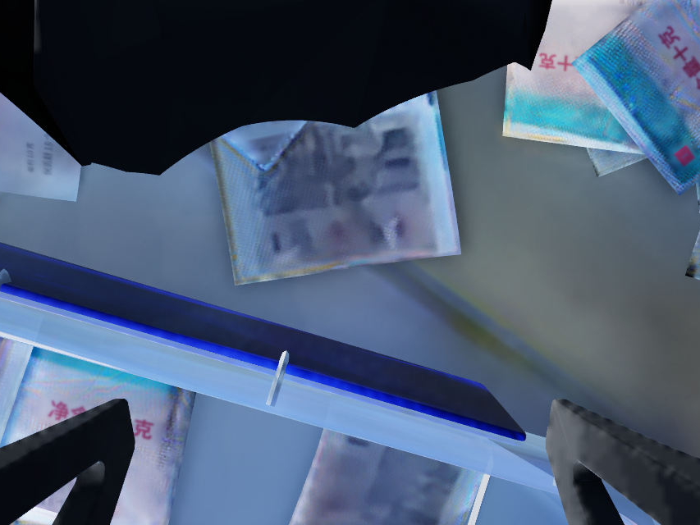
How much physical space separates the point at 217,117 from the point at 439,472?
26.5cm

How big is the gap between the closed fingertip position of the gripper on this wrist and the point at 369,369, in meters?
0.050

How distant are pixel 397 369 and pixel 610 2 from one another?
206 mm

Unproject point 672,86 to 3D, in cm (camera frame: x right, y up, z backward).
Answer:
(15.3, 8.4, -24.6)

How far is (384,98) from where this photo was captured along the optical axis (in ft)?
0.057

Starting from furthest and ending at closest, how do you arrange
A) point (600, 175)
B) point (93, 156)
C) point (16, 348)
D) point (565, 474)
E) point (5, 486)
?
point (600, 175), point (16, 348), point (565, 474), point (5, 486), point (93, 156)

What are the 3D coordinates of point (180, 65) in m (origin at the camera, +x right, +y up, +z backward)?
(-0.006, 0.007, -0.018)

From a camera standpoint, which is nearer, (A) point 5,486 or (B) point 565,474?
(A) point 5,486

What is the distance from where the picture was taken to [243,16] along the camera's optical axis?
0.060ft

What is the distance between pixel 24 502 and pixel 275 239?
17.1cm

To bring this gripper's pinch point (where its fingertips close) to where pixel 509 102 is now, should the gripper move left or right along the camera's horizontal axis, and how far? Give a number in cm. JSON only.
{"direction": "right", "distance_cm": 8.1}

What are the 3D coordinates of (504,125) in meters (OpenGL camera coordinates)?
(0.076, 0.068, -0.256)

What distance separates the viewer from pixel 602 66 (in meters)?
0.249

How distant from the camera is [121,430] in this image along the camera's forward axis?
0.117 m

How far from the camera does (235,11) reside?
1.8 centimetres

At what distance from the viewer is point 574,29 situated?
0.822 ft

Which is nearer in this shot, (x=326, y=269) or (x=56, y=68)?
(x=56, y=68)

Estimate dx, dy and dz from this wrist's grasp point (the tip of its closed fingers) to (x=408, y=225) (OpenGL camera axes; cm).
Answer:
(3.1, 5.6, -12.8)

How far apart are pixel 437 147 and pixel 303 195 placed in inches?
2.73

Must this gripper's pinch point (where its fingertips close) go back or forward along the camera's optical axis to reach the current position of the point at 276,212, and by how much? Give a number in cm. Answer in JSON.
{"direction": "forward", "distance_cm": 12.3}

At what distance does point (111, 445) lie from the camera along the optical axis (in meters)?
0.113

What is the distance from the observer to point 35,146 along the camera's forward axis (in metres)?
0.239

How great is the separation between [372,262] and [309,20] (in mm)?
236

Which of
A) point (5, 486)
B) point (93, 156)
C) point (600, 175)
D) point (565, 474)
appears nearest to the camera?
point (93, 156)

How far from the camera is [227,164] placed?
9.70 inches

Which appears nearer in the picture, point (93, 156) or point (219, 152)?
point (93, 156)
